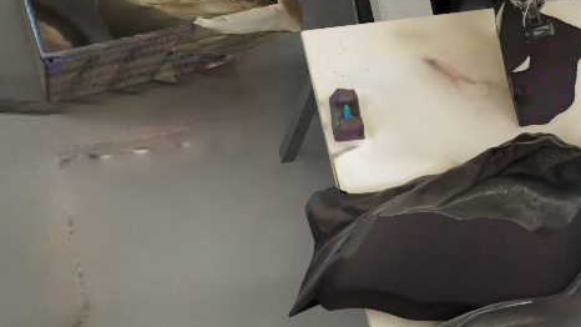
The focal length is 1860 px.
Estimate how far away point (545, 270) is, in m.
4.337
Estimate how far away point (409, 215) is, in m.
4.290
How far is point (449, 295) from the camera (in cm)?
434.7
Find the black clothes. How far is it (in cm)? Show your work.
Pixel: (439, 248)
Opposite edges: (457, 166), (524, 299)
Size in pixels = sqrt((524 - 457)^2 + (299 - 166)^2) = 149 px
Real size: about 35.1 cm
Depth = focal length * real size / size in pixels = 1860 * 35.1 / 149 = 438.2 cm
